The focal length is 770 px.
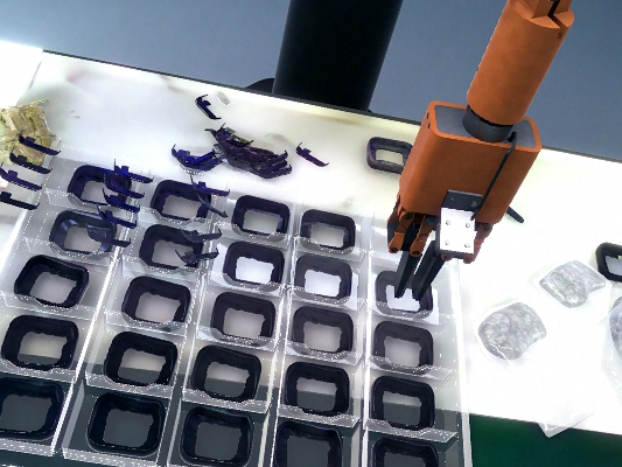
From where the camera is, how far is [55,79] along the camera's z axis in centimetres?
82.7

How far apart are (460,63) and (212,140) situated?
175.1 cm

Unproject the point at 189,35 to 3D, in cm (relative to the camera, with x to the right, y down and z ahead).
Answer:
(-35.0, -57.1, 222.4)

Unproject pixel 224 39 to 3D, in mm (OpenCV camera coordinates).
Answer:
(-252, -568, 2246)

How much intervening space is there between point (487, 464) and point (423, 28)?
2.068 m

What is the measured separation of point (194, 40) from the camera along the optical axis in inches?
87.16

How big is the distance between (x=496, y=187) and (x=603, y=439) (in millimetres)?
261

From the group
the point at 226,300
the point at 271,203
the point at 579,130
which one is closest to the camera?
the point at 226,300

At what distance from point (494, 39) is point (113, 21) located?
1889mm

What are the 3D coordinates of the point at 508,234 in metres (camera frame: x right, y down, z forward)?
(0.210, 0.001, 0.809)

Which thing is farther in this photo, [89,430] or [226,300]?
[226,300]

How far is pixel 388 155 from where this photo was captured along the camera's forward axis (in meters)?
0.853

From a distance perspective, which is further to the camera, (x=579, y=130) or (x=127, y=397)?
(x=579, y=130)

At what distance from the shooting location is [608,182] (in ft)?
2.950

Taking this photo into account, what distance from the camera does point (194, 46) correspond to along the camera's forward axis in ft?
7.205

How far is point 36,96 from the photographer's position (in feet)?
2.641

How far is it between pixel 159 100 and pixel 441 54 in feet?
5.705

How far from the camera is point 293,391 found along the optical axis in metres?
0.628

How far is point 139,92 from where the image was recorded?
84.0cm

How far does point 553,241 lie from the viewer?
81.5cm

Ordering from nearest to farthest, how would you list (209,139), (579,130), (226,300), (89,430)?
(89,430) → (226,300) → (209,139) → (579,130)

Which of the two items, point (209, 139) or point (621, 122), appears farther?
point (621, 122)

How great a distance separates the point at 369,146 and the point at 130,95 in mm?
265
